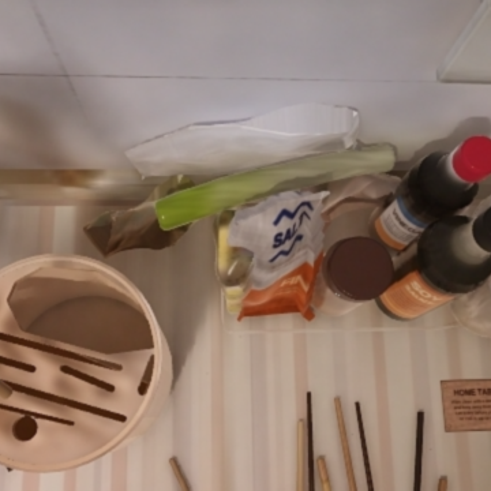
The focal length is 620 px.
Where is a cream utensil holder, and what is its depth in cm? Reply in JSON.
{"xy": [66, 329], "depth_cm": 59.8}
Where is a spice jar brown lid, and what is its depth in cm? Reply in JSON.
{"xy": [355, 284], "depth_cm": 54.2}
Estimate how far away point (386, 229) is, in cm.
62.8
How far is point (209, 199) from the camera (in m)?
0.535
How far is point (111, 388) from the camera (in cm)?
48.3
